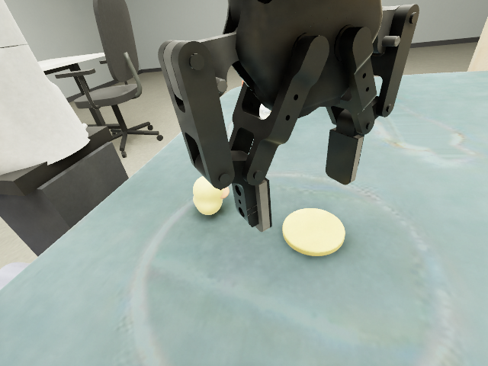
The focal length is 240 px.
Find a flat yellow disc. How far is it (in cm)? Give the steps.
Position in the image: (324, 239)
Edge pixels: (283, 232), (344, 232)
Size in pixels = 344 − 283 = 61 px
Physical size ≈ 4.7 cm
Depth = focal length × physical size ÷ size in pixels = 240 × 4.7 ÷ 61 = 18.5 cm
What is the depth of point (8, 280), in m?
0.636
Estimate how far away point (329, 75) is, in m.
0.117
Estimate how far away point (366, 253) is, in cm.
17.9
